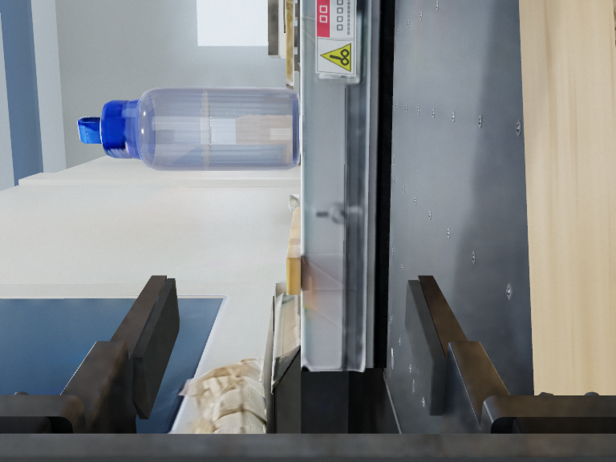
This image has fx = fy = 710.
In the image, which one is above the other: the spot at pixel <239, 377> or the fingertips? The fingertips.
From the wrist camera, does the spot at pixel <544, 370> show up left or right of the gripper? Right.
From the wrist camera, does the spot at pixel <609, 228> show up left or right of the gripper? Right.
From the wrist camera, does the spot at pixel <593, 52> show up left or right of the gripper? Right.
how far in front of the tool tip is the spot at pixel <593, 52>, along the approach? 68 mm.
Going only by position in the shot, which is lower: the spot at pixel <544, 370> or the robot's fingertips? The spot at pixel <544, 370>.
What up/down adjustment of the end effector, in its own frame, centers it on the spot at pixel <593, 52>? 58 mm up.
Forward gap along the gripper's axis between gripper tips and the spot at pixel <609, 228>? 36 mm.
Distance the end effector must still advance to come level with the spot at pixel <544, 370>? 72 mm.
